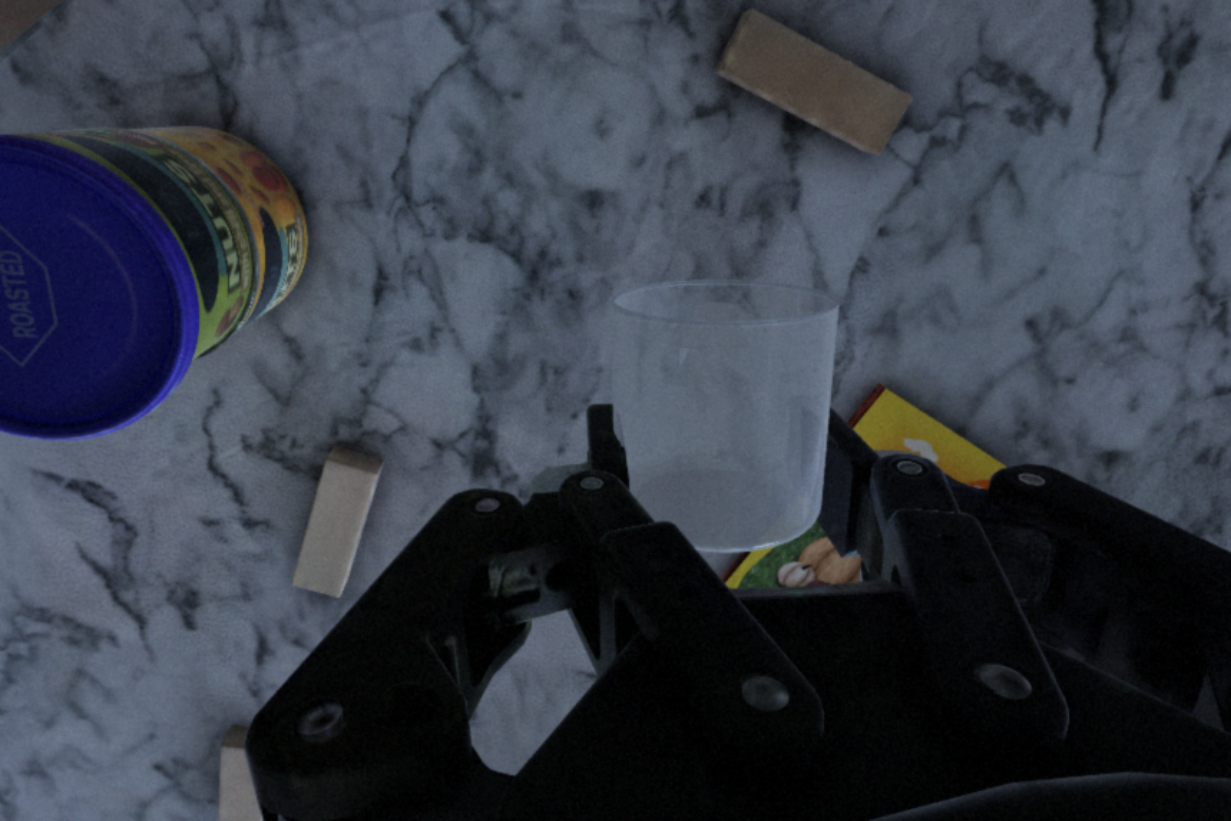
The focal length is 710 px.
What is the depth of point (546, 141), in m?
0.303
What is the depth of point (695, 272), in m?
0.325
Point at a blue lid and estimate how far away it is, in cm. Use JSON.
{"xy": [32, 323], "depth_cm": 20.1}
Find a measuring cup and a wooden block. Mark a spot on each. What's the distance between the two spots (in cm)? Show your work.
Measuring cup: pixel (694, 363), depth ~ 12.8 cm
Wooden block: pixel (327, 532), depth ~ 34.9 cm
Offset in the image plane ~ 16.6 cm
Depth offset = 34.9 - 12.8 = 22.1 cm
Straight-line distance = sqrt(offset in the image plane**2 + depth offset**2) = sqrt(16.6**2 + 22.1**2) = 27.6 cm
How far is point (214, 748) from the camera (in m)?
0.415
